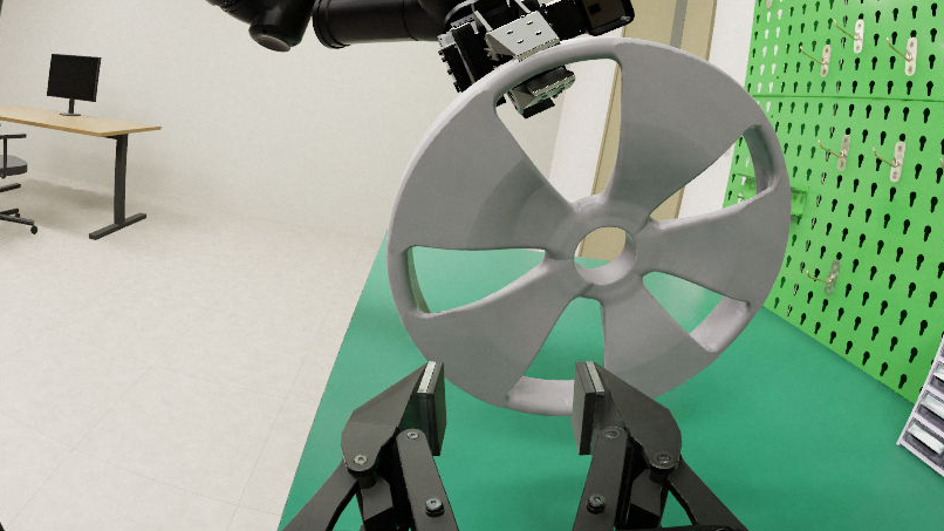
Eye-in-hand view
how to center the jaws on the point at (452, 232)? left or right, up or down, how much
Shift 35mm to the left and 22mm up.

fingertips—the gray wheel seen at (670, 136) distance?
Distance is 192mm.

Gripper needs to face the point at (526, 114). What's the shift across and up/down?
Slide 12mm to the right and 93mm up.

need to line the fingers up with the point at (556, 429), which way, left or right?
From what I can see, right.

Would you say the end effector should go up or down, in its camera view, to point directly at the point at (556, 429)?
Down, in its own frame.

How far does the hand have to reach forward to get level with the point at (452, 232)?
I'd say 142mm.

